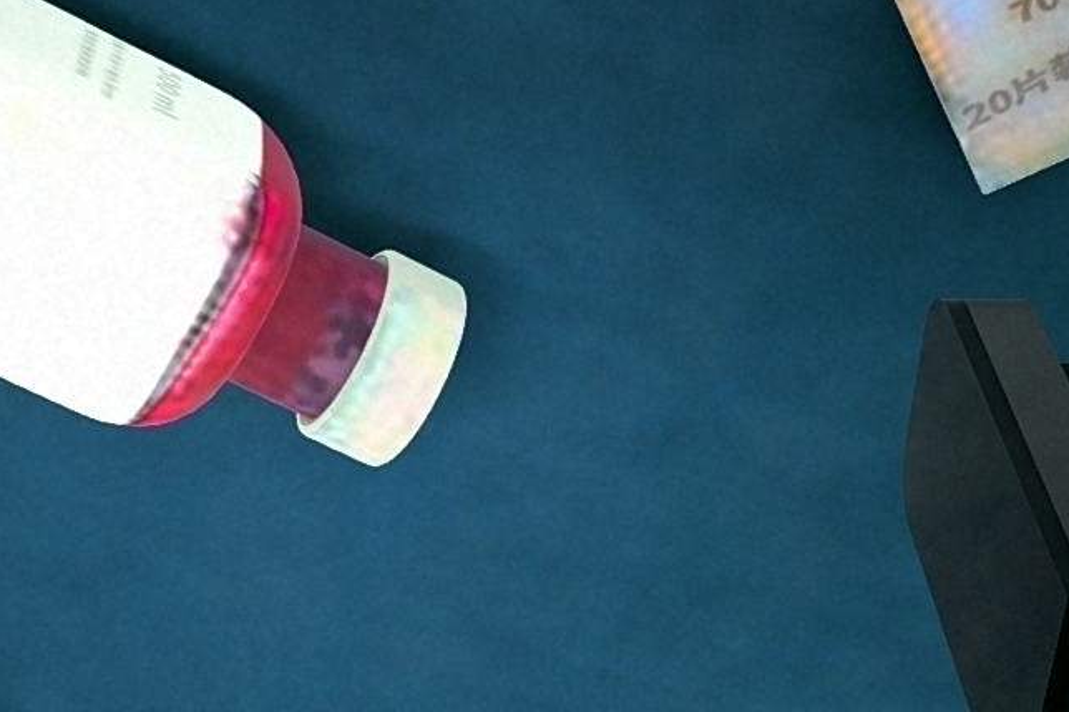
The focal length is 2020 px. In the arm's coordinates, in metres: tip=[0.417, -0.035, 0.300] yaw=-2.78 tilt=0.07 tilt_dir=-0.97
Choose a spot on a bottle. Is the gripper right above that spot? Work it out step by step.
Bottle: pixel (39, 178)
Spot straight below the gripper: above the picture
Offset right in the picture ≈ -0.063 m
Offset up in the picture ≈ -0.066 m
Picture right, in the arm's axes = (cos(yaw), sin(yaw)) = (cos(-2.78), sin(-2.78)) = (-0.935, -0.354)
Picture up, in the arm's axes = (-sin(yaw), cos(yaw)) = (0.354, -0.935)
Move = offset right × picture right + offset up × picture up = -0.063 × (-0.935, -0.354) + (-0.066) × (0.354, -0.935) = (0.036, 0.084) m
Target = tip + move = (0.417, -0.035) + (0.036, 0.084) = (0.453, 0.049) m
Distance to move = √(0.036² + 0.084²) = 0.091 m
Lined up (within 0.02 m)? 0.091 ≥ 0.02, so no
